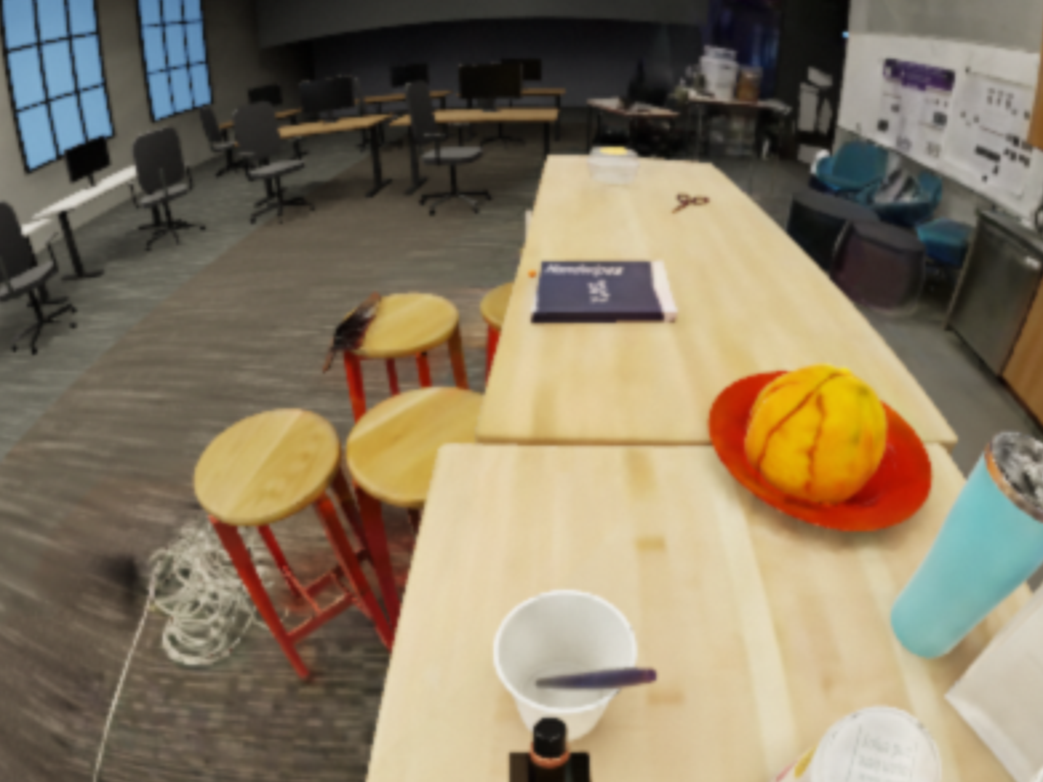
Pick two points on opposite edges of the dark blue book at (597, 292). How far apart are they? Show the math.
True size ~ 20.7 cm
Edges: (536, 292), (669, 292)
Size in the image = 669 - 536 = 133 px
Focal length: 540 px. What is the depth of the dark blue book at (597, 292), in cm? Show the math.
Depth = focal length * true size / size in the image = 540 * 20.7 / 133 = 84.0 cm
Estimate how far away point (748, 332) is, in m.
0.745
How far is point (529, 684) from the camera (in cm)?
33.3
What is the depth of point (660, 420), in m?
0.580
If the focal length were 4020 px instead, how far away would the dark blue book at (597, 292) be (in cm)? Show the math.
Depth = focal length * true size / size in the image = 4020 * 20.7 / 133 = 625.7 cm
